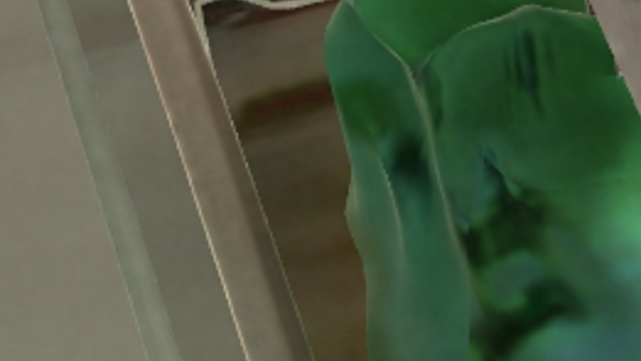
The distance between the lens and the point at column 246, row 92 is 149 cm.
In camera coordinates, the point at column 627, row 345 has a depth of 100 cm.
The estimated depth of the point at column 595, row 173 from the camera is 94 cm.
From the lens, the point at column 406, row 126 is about 102 cm away.
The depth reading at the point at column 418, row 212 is 102 cm.
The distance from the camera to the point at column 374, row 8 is 101 cm.
